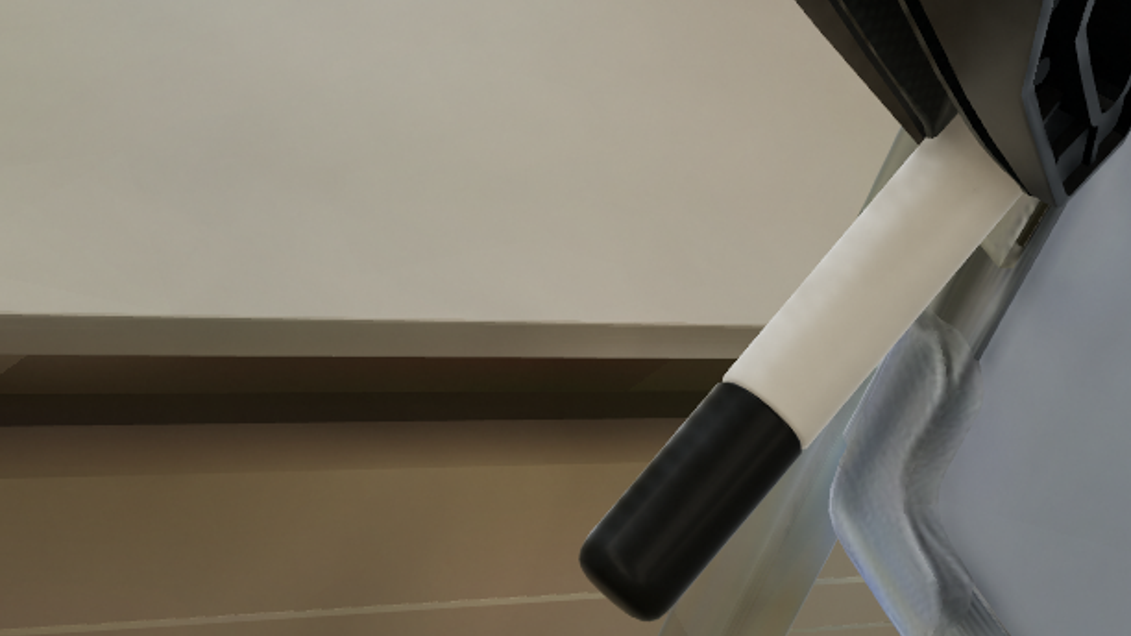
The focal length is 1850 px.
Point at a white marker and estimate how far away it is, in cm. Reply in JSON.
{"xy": [937, 220], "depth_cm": 18.5}
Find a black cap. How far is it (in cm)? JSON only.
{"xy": [741, 461], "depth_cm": 17.7}
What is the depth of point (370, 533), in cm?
43.3
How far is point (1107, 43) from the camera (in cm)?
18.2
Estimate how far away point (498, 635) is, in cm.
47.3
